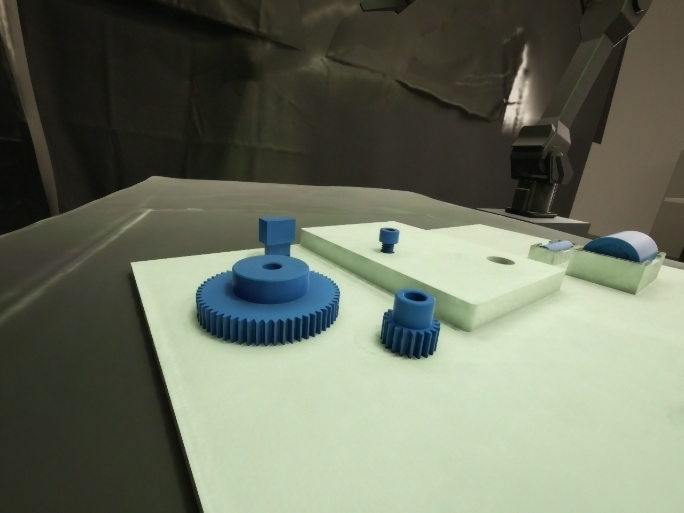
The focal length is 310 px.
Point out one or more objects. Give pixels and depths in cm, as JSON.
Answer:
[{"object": "small blue screw", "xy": [391, 234], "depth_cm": 19.2}, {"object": "blue peg", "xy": [274, 238], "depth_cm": 20.4}, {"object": "thick blue cylinder", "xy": [634, 241], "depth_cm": 20.9}, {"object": "large blue gear", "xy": [276, 301], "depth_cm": 12.7}, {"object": "small blue gear", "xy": [416, 326], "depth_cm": 11.5}]

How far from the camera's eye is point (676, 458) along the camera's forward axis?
0.083 metres

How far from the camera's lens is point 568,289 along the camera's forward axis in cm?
19.9

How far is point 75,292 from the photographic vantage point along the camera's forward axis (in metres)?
0.158

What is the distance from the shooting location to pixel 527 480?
7.3 cm

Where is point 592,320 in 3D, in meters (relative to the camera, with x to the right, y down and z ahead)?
(0.127, 0.033, 0.159)

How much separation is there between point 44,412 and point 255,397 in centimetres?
5.9

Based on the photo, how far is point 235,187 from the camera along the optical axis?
0.638 m

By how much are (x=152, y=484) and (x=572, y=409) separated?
0.388 ft

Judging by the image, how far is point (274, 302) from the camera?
0.415ft

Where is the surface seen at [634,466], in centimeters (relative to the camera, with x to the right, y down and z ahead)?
(7.4, 5.3, 7.9)

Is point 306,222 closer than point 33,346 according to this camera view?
No

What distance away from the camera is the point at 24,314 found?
13.5cm

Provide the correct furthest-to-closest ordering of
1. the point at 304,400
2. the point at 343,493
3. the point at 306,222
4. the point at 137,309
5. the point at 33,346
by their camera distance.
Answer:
the point at 306,222 > the point at 137,309 > the point at 33,346 > the point at 304,400 > the point at 343,493

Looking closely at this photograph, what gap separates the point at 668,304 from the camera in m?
0.189

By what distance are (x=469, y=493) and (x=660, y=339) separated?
5.60 inches

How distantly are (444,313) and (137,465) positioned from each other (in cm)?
12.2

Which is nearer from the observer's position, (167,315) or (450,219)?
(167,315)
